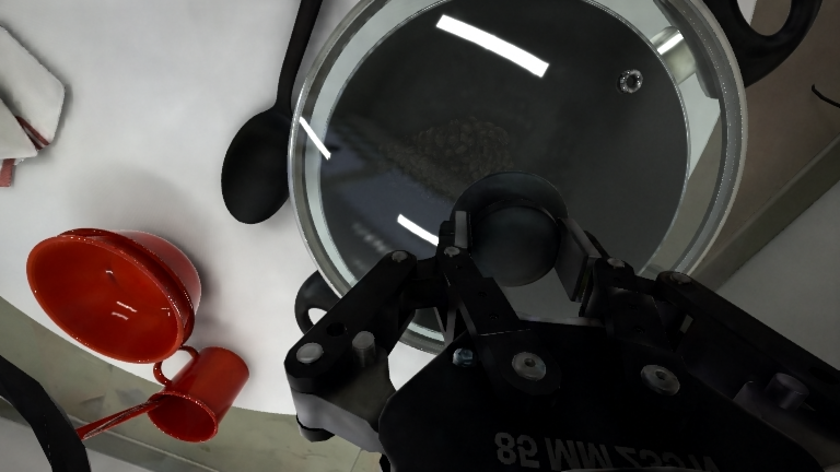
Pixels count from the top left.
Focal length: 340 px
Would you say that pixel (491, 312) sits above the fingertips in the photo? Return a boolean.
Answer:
False
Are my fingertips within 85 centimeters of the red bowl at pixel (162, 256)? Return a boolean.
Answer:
True
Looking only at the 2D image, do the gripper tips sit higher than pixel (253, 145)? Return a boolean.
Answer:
False
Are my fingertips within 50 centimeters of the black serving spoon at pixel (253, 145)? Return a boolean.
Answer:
True
